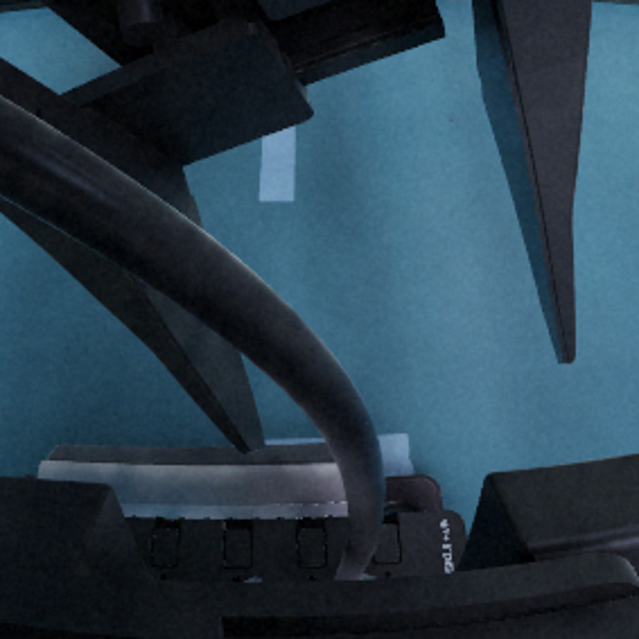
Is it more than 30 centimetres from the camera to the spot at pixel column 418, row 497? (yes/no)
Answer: No.
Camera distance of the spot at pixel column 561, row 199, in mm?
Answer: About 117 millimetres.
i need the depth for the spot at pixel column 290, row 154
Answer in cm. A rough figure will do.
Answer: Approximately 35 centimetres.
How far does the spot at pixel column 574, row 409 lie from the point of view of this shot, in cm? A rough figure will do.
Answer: It's about 27 centimetres away.
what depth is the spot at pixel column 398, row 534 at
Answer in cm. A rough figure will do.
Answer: 19 centimetres.
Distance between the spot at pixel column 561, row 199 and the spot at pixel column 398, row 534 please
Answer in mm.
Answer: About 111 millimetres apart.
